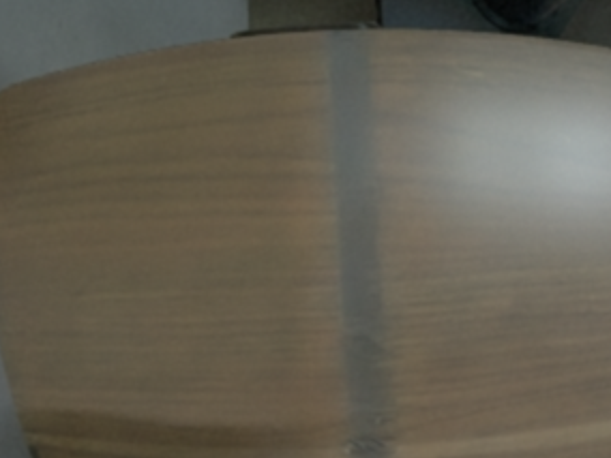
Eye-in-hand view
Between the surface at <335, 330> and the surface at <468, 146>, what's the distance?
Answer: 11.0cm
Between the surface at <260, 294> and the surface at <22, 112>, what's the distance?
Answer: 17.2cm
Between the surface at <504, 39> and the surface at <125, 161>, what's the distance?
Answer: 19.8cm
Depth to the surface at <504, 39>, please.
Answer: 20.1cm
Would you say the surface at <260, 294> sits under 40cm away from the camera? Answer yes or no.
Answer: Yes
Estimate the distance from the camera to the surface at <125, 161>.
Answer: 22.1cm
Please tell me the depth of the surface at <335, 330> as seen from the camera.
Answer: 22.0cm
